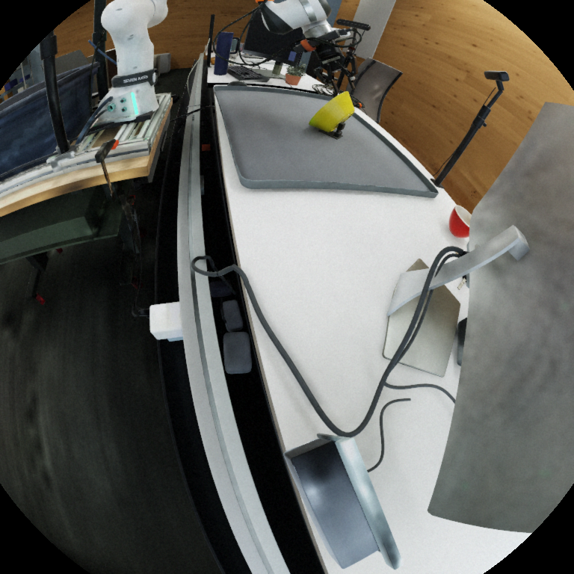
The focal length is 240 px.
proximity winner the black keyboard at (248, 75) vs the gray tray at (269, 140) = The gray tray
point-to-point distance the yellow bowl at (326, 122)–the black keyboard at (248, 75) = 76 cm
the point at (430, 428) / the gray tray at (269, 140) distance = 72 cm
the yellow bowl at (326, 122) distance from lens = 61 cm
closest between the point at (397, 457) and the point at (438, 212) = The point at (397, 457)
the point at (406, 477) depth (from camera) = 23 cm
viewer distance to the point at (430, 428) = 27 cm
